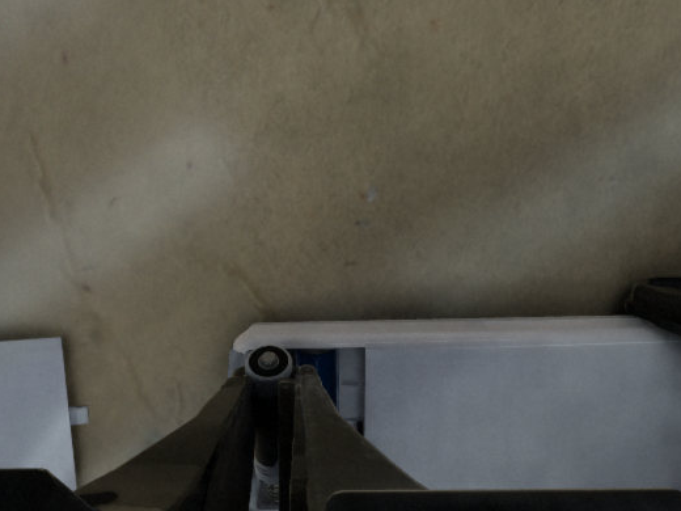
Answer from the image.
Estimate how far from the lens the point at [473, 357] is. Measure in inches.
~6.1 in
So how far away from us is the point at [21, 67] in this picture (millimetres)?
~147 mm
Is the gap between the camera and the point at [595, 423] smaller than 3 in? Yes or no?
No
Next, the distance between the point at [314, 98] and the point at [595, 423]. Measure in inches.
~4.3 in
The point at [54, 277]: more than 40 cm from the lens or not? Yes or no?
No
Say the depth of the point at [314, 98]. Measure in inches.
~6.1 in
